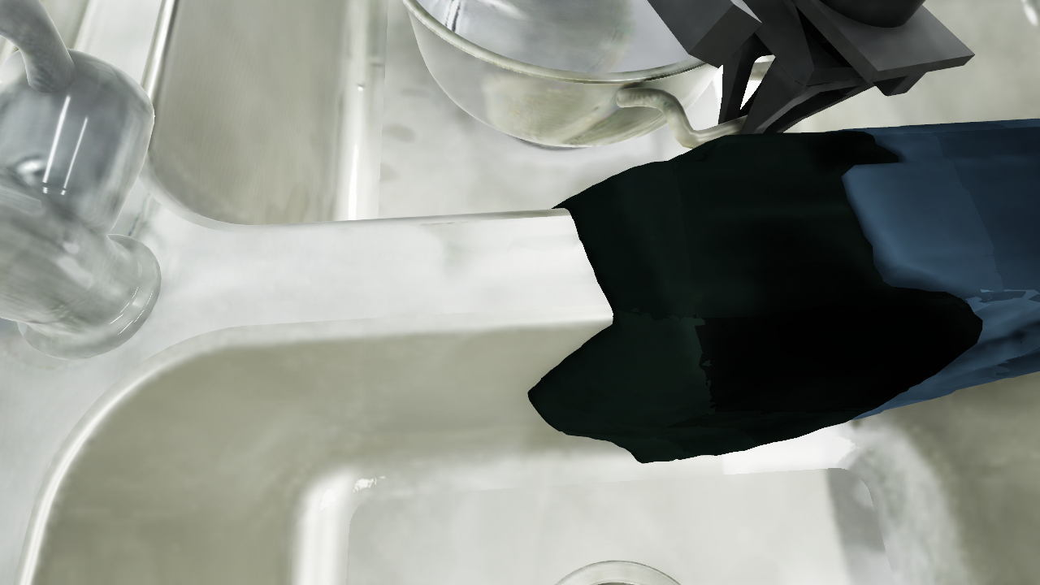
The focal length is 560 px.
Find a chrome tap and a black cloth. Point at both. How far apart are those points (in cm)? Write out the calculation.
Chrome tap: at (80, 285), depth ≈ 16.6 cm
Black cloth: at (732, 266), depth ≈ 16.8 cm
Offset across the image ≈ 19.3 cm
Depth offset = 16.8 − 16.6 = 0.2 cm
Straight-line distance = √(offset across the image² + depth offset²) = √(19.3² + 0.2²) = 19.3 cm
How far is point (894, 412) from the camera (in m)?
0.31
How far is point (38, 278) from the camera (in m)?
0.15
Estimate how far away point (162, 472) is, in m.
0.21
